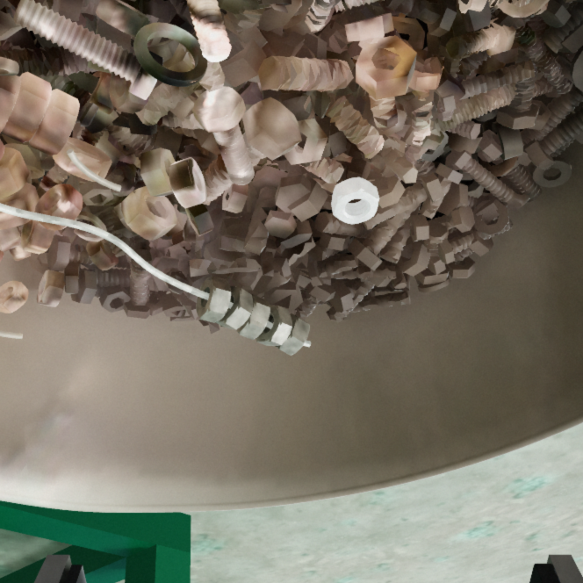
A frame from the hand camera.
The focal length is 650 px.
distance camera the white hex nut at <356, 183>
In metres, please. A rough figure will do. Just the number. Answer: 0.19
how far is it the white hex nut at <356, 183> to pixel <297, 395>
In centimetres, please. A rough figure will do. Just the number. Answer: 13
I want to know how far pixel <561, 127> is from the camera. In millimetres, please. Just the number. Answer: 229
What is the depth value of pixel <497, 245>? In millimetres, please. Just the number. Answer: 273
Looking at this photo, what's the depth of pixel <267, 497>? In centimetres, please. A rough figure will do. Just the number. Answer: 28
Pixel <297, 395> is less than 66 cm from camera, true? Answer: yep
